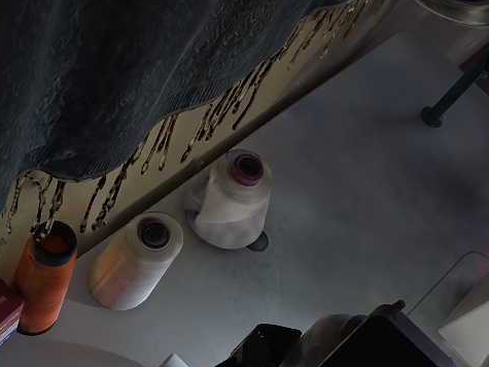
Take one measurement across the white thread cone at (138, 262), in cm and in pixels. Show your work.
Physical size ≈ 5.1 cm
Edges: (113, 240), (158, 281)
Size in pixels = √((158 − 113)² + (281 − 240)²) = 61 px
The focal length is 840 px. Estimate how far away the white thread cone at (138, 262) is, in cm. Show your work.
Depth = focal length × physical size / size in pixels = 840 × 5.1 / 61 = 70.2 cm
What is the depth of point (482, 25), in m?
0.603
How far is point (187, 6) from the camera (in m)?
0.406
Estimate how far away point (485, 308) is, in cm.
74.0
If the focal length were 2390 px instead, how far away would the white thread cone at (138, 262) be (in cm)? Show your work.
Depth = focal length × physical size / size in pixels = 2390 × 5.1 / 61 = 199.8 cm
